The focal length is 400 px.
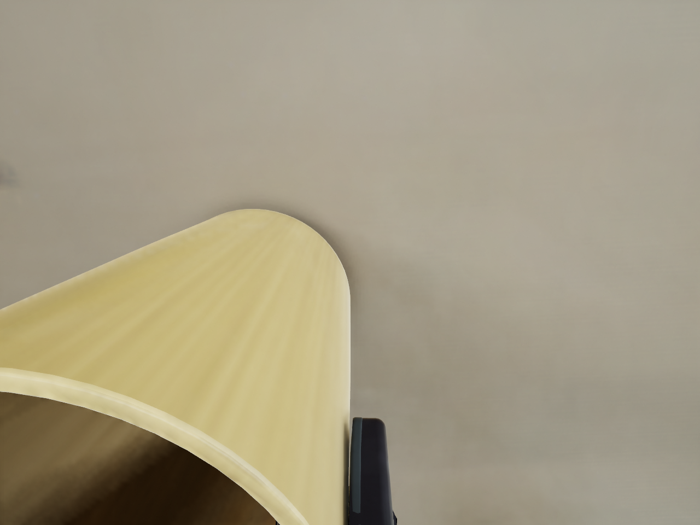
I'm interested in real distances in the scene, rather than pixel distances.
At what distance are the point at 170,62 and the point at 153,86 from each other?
0.012 metres

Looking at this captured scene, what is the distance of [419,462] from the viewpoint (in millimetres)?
203

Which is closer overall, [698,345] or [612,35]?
[612,35]

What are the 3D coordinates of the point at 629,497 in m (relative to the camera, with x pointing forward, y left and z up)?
(0.209, -0.146, -0.123)

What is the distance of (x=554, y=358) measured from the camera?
188 mm

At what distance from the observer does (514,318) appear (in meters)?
0.182

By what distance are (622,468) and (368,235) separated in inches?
7.05

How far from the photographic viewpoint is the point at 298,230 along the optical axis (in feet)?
0.486

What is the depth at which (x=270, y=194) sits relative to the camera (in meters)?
0.168

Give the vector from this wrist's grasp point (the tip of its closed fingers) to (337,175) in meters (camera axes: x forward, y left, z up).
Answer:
(0.083, 0.003, 0.077)

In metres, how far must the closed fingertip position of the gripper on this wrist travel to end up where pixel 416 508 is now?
0.160

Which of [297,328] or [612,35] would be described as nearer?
[297,328]

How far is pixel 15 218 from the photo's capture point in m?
0.171

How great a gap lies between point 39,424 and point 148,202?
0.097 m

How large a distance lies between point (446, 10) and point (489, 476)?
0.216 m

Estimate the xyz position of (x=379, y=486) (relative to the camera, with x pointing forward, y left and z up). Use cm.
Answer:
(6.2, -0.5, -3.5)

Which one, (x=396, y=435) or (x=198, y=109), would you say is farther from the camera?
(x=396, y=435)

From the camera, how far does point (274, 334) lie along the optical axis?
7.0 centimetres

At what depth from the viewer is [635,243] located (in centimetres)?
17.3

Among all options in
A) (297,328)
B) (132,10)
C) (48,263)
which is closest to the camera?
(297,328)

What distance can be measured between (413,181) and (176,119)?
0.099m

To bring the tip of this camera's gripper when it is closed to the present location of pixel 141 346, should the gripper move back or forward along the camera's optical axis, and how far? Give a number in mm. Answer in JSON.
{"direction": "back", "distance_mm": 34}

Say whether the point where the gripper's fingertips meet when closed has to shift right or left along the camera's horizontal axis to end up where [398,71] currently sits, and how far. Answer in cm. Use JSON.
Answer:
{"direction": "right", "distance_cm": 2.1}

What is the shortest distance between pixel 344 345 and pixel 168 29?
137mm

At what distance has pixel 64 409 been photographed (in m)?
0.105

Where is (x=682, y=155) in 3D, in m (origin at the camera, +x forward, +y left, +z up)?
(0.163, -0.136, 0.044)

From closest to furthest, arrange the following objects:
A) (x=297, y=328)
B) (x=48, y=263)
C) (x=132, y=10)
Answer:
(x=297, y=328), (x=132, y=10), (x=48, y=263)
